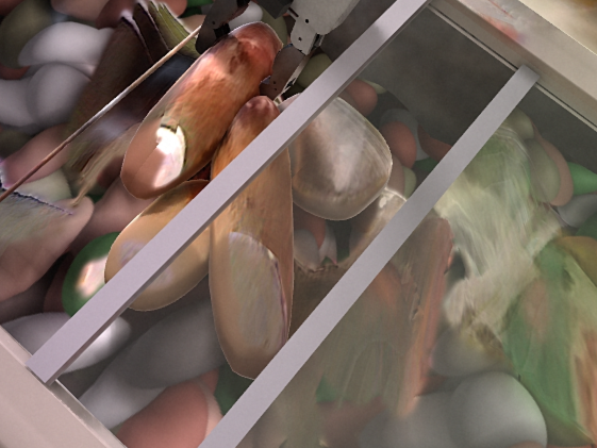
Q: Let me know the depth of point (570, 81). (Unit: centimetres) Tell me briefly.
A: 79 centimeters.
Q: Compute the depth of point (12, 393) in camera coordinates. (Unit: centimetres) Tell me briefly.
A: About 57 centimeters from the camera.
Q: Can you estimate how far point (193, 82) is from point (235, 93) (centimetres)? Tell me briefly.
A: My estimate is 6 centimeters.
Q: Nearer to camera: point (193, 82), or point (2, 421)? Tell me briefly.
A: It's point (2, 421).
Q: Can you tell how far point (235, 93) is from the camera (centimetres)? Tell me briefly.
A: About 87 centimeters from the camera.
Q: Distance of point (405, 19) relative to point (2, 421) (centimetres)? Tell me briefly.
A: It's about 61 centimeters.
